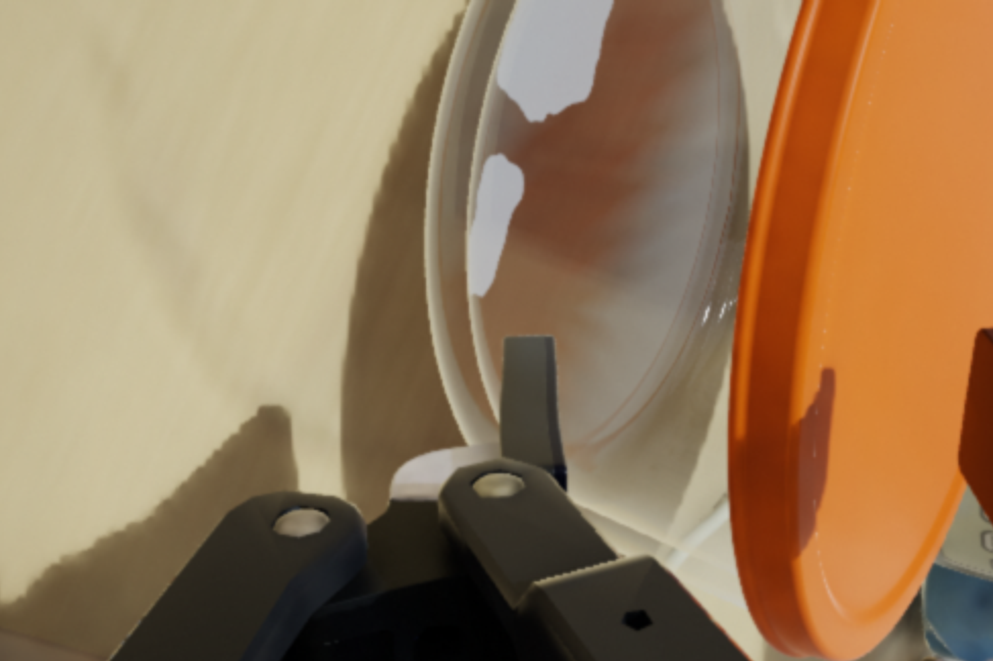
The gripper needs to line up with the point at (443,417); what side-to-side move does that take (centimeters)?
left by 5 cm

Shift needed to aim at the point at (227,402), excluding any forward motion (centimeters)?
left by 7 cm; down by 1 cm

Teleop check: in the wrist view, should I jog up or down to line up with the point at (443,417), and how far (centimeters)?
down by 3 cm

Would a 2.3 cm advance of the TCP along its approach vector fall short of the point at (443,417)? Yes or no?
yes

